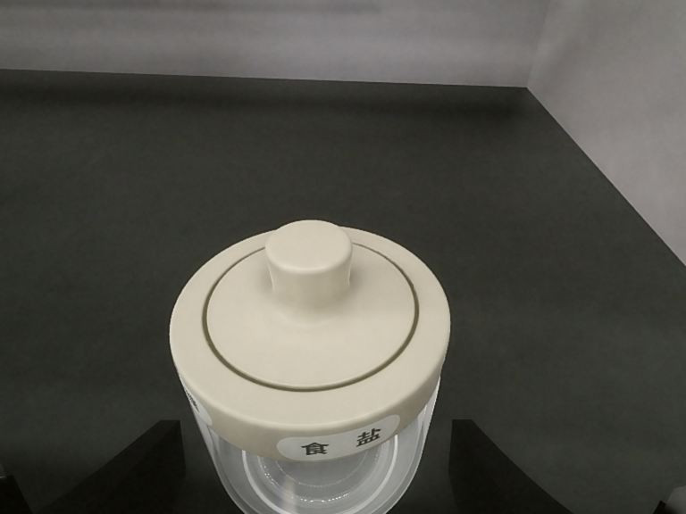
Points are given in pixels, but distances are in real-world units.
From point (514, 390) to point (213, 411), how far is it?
0.477ft

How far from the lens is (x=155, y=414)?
0.175 metres

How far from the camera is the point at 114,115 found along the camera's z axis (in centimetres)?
47.5

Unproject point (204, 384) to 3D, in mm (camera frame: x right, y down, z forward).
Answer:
(-32, 30, 94)

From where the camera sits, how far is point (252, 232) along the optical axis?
28.5cm

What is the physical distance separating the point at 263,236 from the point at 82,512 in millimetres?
88

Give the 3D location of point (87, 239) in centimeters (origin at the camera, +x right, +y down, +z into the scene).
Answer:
(-17.7, -1.2, 27.8)

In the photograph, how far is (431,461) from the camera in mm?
160

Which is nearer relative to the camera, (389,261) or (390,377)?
(390,377)

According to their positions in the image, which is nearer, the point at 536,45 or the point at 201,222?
the point at 201,222

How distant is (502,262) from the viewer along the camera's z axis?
0.259 m

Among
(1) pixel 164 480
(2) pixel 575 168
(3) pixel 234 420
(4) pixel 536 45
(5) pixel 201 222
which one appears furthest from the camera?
(4) pixel 536 45

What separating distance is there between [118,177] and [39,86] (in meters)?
0.365

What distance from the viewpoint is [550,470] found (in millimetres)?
157

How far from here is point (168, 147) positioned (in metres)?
0.402

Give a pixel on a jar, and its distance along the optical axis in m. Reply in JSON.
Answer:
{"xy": [353, 461], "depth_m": 0.099}

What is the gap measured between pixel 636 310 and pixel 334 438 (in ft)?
0.708

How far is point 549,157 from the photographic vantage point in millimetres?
387
